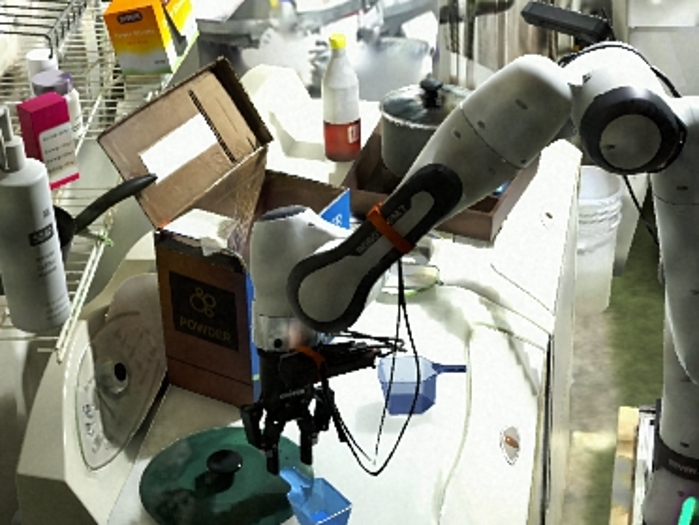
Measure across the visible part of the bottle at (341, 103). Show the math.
True span ≈ 25.1 cm
Edges: (341, 33), (341, 161)
Span in the image = 161 − 33 = 128 px
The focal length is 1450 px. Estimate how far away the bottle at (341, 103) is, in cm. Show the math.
Distance = focal length × true span / span in the image = 1450 × 25.1 / 128 = 284.3 cm
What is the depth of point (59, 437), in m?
1.97
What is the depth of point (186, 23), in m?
2.52
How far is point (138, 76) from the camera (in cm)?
243.9
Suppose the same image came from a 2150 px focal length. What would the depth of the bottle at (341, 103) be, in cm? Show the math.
Distance = focal length × true span / span in the image = 2150 × 25.1 / 128 = 421.6 cm
